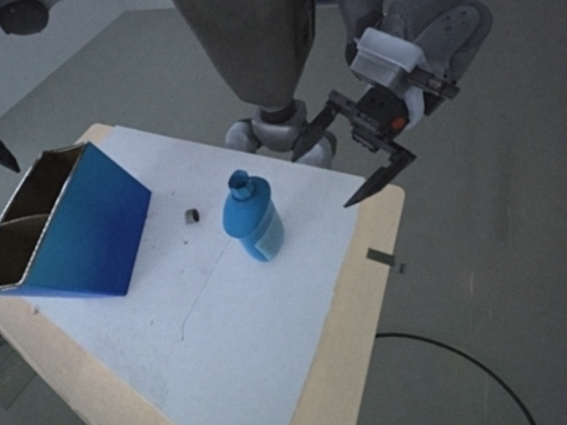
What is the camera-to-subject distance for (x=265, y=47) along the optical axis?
0.31 m

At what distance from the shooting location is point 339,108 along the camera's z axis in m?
0.24

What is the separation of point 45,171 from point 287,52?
0.49 m

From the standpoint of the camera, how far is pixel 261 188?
0.799 feet

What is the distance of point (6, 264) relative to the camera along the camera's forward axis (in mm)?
284

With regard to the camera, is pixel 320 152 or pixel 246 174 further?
pixel 320 152

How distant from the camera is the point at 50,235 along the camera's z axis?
27.2 centimetres

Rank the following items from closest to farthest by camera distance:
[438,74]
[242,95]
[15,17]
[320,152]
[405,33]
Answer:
[438,74]
[405,33]
[15,17]
[242,95]
[320,152]

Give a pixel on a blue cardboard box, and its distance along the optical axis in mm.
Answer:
(80, 226), 314 mm

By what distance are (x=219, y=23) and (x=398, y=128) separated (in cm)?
28.7

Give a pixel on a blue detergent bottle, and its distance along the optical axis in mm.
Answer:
(250, 196), 230 mm

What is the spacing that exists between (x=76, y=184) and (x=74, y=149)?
3.58 inches

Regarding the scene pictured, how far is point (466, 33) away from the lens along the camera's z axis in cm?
19.7

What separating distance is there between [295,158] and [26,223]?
1.410 feet

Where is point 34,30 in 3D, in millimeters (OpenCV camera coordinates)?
(-369, -267, 286)

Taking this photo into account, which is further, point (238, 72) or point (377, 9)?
point (238, 72)

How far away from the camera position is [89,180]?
0.34 meters

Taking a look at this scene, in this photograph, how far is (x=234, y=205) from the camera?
0.23 metres

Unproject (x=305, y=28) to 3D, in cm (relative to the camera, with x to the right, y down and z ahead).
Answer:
(3.0, -28.9, 33.4)
